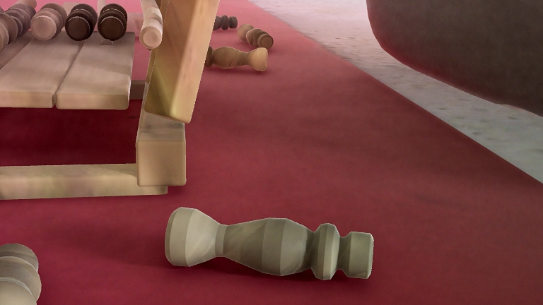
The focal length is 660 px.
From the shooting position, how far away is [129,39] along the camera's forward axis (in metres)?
0.503

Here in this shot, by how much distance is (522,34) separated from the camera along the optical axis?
1.160 ft

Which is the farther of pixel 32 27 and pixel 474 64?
pixel 32 27

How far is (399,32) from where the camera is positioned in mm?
490

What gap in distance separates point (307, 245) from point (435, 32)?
0.803 ft

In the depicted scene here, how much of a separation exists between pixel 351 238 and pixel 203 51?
0.430 ft

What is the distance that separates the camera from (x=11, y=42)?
0.465m

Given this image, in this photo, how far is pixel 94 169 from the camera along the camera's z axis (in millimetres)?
325

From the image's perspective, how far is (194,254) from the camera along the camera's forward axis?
242mm

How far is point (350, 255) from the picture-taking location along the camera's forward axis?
9.25 inches

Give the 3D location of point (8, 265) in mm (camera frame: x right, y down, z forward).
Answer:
(-83, 36, 207)

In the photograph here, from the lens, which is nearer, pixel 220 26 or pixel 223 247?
pixel 223 247

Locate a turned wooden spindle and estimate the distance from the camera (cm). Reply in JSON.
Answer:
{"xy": [244, 32], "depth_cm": 79.1}

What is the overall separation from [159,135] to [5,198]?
7.8 cm

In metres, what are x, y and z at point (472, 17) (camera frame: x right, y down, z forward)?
(0.119, -0.080, 0.388)

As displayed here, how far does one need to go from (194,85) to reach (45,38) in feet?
0.642

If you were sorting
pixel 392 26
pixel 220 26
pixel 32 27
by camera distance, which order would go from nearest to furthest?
pixel 32 27 < pixel 392 26 < pixel 220 26

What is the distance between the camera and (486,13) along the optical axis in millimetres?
376
